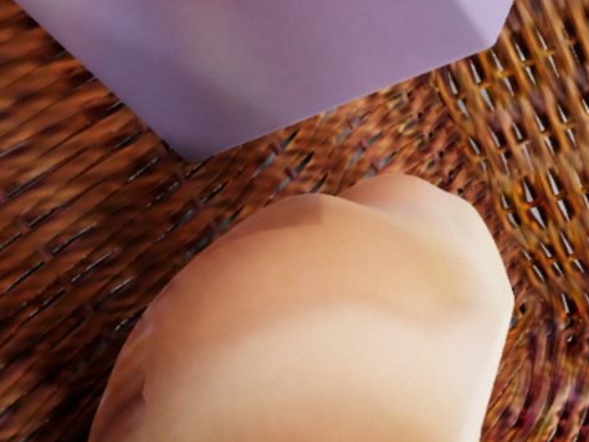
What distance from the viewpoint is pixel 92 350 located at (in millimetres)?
130

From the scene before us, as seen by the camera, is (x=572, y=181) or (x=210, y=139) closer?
(x=210, y=139)

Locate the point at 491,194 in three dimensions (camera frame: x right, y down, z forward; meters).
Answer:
(0.047, -0.006, 0.199)

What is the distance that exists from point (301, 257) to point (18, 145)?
0.166 feet

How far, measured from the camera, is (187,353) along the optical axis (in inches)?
3.71

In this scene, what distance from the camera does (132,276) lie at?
135 millimetres

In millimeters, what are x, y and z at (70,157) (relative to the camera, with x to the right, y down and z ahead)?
(-34, -10, 130)

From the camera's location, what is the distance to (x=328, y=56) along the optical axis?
0.102 metres

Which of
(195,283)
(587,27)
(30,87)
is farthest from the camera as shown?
(587,27)

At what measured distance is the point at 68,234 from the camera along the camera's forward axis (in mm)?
129

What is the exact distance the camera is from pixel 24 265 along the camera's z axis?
12.4 centimetres

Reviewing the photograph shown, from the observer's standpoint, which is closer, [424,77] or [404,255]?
[404,255]

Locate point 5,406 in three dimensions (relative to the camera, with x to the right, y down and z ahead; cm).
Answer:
(-4.0, 2.6, 12.0)

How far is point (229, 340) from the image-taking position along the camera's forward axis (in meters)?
0.093

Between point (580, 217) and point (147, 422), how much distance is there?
0.436 feet

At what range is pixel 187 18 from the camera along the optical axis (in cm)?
10.8

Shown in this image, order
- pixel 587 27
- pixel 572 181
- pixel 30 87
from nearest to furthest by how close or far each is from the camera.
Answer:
pixel 30 87 < pixel 587 27 < pixel 572 181

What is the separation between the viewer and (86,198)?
0.129 metres

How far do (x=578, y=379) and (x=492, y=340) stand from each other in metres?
0.097

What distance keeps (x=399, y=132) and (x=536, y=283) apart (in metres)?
0.058

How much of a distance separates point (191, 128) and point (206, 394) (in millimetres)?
51

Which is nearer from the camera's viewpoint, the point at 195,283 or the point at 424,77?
the point at 195,283
